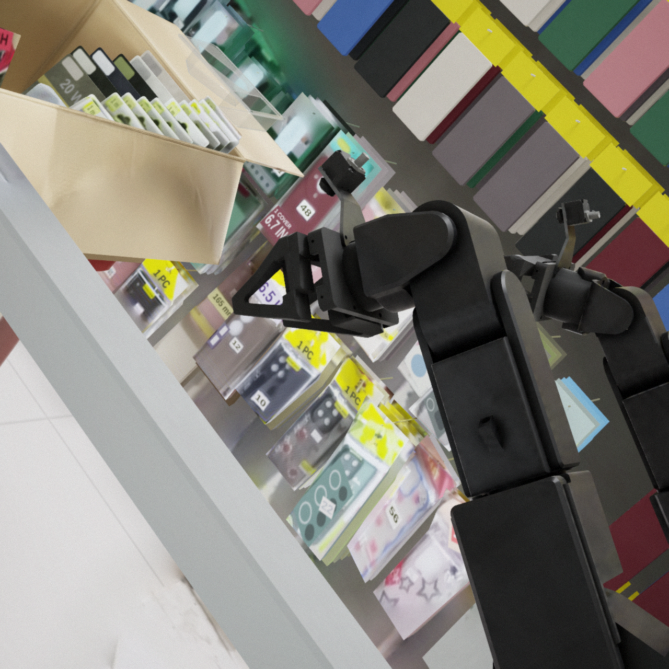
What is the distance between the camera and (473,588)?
791 mm

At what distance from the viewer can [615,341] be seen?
1.236 meters

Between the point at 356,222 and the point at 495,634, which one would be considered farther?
the point at 356,222

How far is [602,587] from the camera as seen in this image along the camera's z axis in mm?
766

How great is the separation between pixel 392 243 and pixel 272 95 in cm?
130.8

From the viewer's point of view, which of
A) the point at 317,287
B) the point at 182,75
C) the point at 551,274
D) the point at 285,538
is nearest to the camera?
the point at 285,538

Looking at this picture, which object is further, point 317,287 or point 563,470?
point 317,287

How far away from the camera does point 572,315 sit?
126.1 cm

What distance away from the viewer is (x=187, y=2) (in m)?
2.111

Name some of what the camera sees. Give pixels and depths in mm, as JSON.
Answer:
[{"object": "clear plastic tray", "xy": [248, 116], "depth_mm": 1439}]

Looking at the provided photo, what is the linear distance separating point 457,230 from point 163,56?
0.714 m

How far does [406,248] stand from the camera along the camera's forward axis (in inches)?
33.99

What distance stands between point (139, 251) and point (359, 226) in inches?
15.66

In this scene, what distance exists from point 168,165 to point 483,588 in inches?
25.24

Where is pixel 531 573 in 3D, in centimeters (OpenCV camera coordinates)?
(13.0, 15.8, 77.3)

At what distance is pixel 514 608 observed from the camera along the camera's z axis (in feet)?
2.546

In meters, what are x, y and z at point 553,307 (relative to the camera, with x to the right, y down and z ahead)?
(0.238, -0.030, 1.270)

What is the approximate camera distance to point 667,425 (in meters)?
1.217
